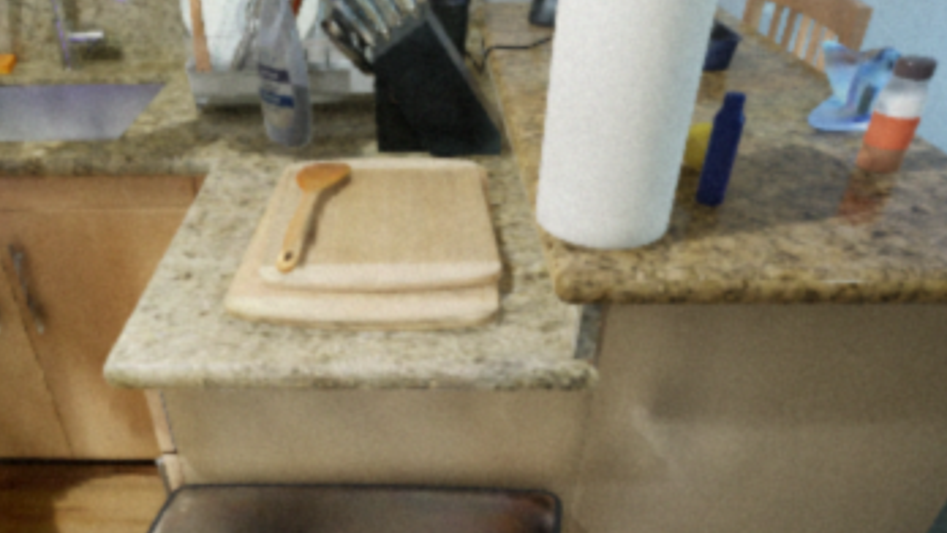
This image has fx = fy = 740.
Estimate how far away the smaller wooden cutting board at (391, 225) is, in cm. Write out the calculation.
Real size ≈ 28.6 cm
Endpoints: (272, 225), (491, 225)
Size in pixels = 491 - 272 = 219 px
Depth = focal length * real size / size in pixels = 740 * 28.6 / 219 = 96.6 cm
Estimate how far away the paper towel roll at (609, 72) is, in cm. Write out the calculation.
Real size ≈ 12.9 cm
Endpoints: (552, 60), (696, 92)
Size in pixels = sqrt((696 - 552)^2 + (92 - 60)^2) = 148 px
Depth = focal length * real size / size in pixels = 740 * 12.9 / 148 = 64.5 cm
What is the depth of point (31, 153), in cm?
128.6
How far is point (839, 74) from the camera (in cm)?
104.6
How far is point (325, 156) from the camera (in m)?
1.242
